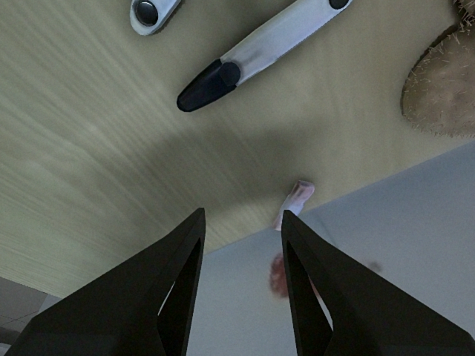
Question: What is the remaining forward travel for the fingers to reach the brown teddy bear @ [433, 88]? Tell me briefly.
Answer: Roughly 5.9cm.

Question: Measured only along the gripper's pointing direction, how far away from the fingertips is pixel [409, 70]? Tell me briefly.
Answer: About 7.9cm.

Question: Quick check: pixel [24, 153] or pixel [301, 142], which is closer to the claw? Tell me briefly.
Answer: Pretty sure it's pixel [301, 142].

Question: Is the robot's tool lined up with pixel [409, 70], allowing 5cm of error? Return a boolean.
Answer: false

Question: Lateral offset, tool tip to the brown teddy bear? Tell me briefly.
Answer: Close to 11.2cm to the right.

